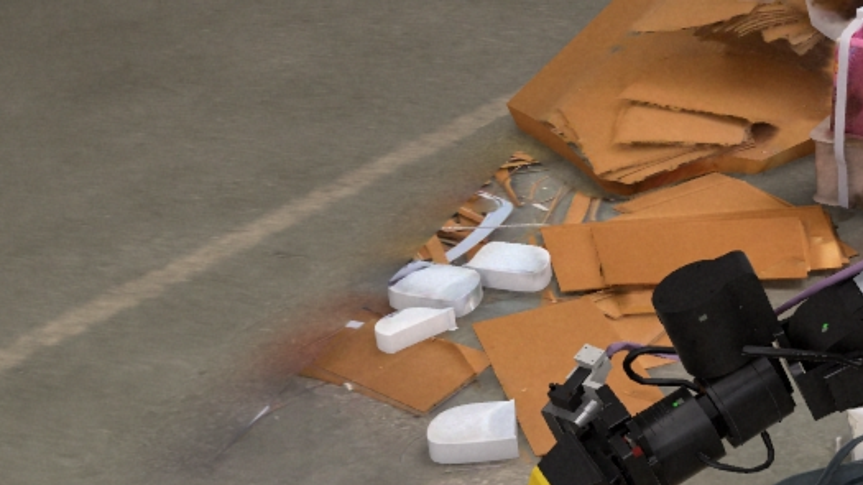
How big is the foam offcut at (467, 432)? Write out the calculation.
Actual size ≈ 7.5 cm
Opposite edges: (427, 436), (517, 429)
Size in pixels = sqrt((517 - 427)^2 + (436 - 429)^2) = 90 px
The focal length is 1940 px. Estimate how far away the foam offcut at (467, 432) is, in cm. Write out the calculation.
Depth = focal length * actual size / size in pixels = 1940 * 7.5 / 90 = 161.7 cm
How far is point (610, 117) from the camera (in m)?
2.10
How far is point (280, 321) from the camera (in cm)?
186.3
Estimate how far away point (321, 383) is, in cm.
175.4
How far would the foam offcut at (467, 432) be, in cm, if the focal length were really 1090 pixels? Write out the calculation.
Depth = focal length * actual size / size in pixels = 1090 * 7.5 / 90 = 90.8 cm
